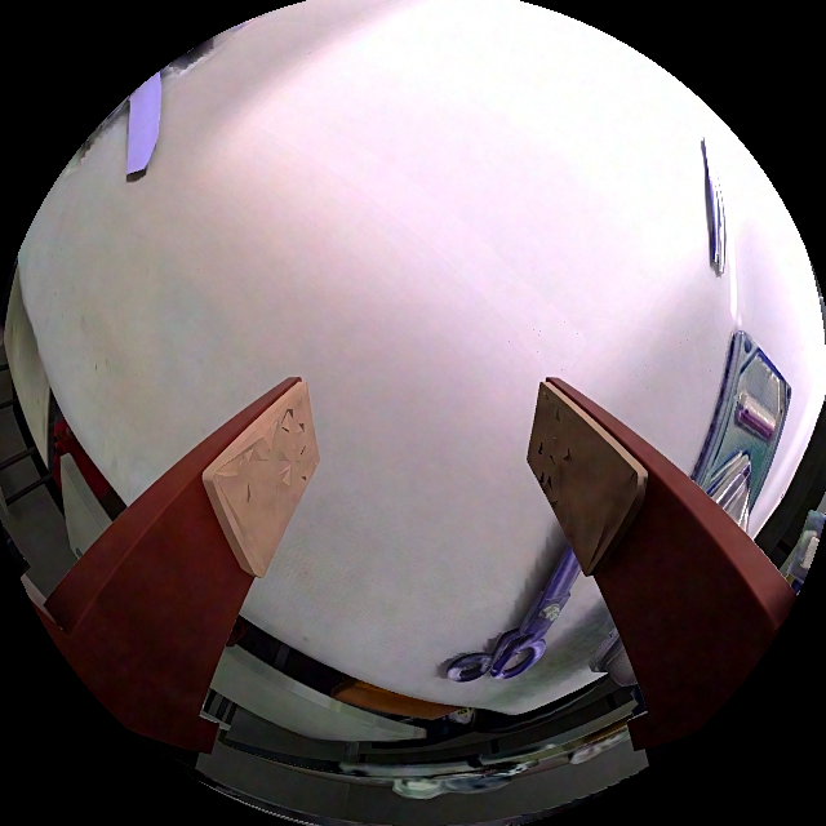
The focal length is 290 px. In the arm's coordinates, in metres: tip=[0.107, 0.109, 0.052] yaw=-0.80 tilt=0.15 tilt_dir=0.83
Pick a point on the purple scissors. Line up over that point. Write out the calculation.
Purple scissors: pixel (551, 605)
Going straight down, the gripper lands at: (422, 380)
Gap right in the image ≈ 0.089 m
Gap up in the image ≈ -0.145 m
Image right, in the arm's axes = (cos(yaw), sin(yaw)) = (cos(-0.80), sin(-0.80)) = (0.697, -0.717)
Image up, in the arm's axes = (-sin(yaw), cos(yaw)) = (0.717, 0.697)
Move = gap right * image right + gap up * image up = 0.089 * (0.697, -0.717) + (-0.145) * (0.717, 0.697) = (-0.042, -0.165) m
Target = tip + move = (0.107, 0.109) + (-0.042, -0.165) = (0.065, -0.056) m
Length of the move = sqrt((-0.042)^2 + (-0.165)^2) = 0.170 m
Lined up before the move (within 0.02 m)? 0.170 >= 0.02, so no
